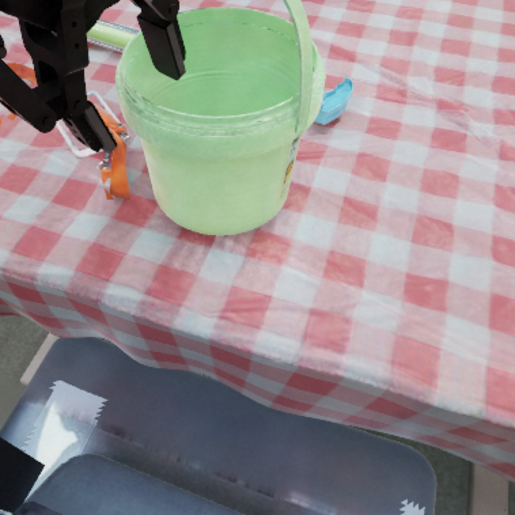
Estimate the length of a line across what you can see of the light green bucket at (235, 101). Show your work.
Physical size ≈ 14.6 cm
Edges: (123, 51), (313, 122)
Size in pixels = √((313 - 123)² + (122 - 51)²) = 203 px
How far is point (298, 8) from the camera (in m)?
0.25
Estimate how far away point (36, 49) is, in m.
0.21
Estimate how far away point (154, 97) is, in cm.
37.6
